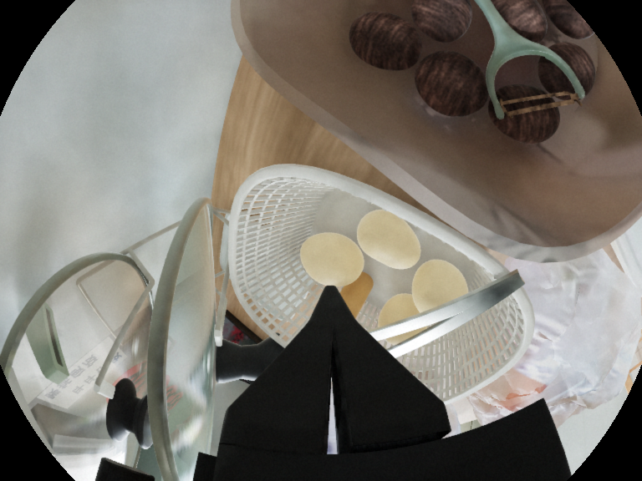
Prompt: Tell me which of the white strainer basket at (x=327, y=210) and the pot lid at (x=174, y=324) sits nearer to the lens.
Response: pot lid

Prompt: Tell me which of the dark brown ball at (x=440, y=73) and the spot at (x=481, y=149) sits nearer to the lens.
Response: dark brown ball at (x=440, y=73)

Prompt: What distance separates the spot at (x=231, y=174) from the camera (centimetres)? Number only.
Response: 26.5

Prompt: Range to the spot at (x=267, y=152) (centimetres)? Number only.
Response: 22.7

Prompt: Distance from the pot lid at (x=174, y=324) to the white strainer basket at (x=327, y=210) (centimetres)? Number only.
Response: 16.5

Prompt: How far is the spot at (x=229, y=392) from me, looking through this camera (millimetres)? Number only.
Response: 369

